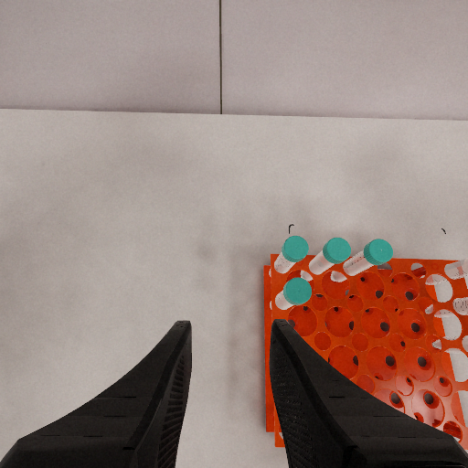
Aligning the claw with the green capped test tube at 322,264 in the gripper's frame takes 0.086 m right and 0.028 m down.
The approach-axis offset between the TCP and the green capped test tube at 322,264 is 0.149 m.
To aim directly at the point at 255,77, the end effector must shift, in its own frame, up.
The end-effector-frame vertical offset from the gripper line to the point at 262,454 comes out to 0.219 m down.
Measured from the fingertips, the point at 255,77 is 0.388 m away.
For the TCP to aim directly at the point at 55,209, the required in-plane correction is 0.224 m left and 0.002 m up.
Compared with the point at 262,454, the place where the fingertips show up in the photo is higher.
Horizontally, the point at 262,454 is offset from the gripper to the right.
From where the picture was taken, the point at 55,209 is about 0.375 m away.
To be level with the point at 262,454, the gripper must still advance 0.118 m.
